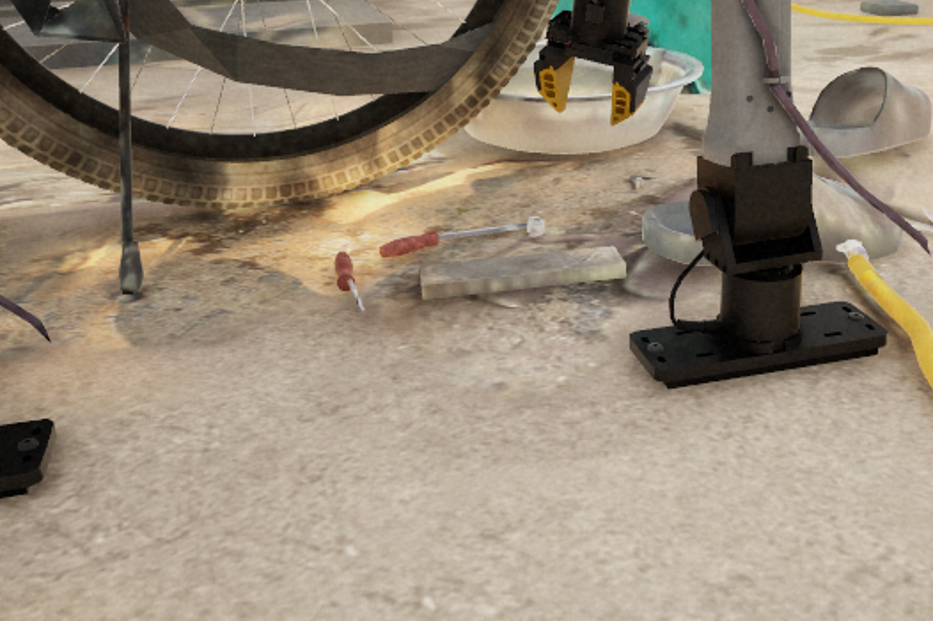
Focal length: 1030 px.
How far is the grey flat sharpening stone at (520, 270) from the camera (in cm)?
97.0
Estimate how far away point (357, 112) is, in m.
1.22
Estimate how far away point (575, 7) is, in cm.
102.8
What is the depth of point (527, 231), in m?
1.09
